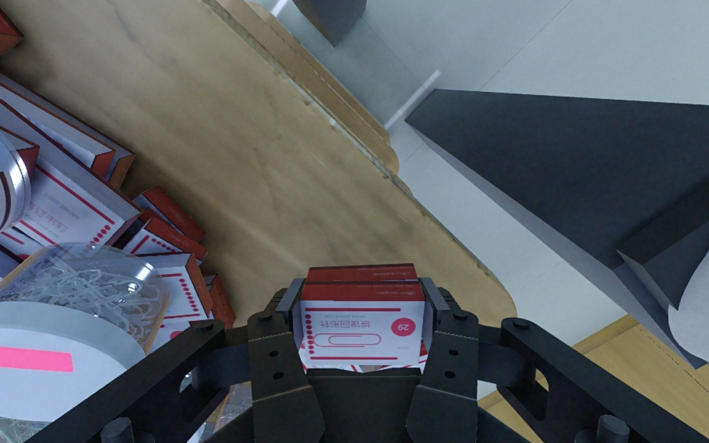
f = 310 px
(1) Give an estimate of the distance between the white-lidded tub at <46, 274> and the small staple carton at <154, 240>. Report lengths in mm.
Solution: About 39 mm.
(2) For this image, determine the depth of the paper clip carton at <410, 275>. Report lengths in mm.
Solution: About 143 mm.
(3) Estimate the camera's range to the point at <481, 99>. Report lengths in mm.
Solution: About 609 mm.
